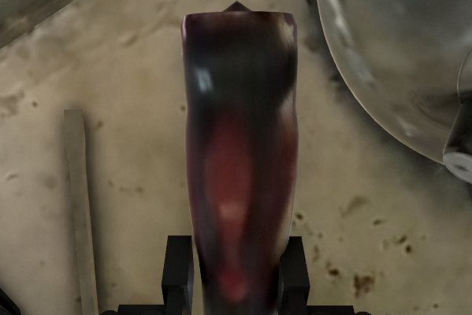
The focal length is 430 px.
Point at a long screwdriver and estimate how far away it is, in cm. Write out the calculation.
Pixel: (247, 249)
Endpoints: (186, 188), (296, 184)
Size in the image = √((296 − 186)² + (188 − 184)²) = 110 px
True size ≈ 3.0 cm
Distance from the camera = focal length × true size ÷ size in the image = 430 × 3.0 ÷ 110 = 11.7 cm
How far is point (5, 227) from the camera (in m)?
0.204
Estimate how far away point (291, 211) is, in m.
0.119
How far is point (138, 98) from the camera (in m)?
0.197
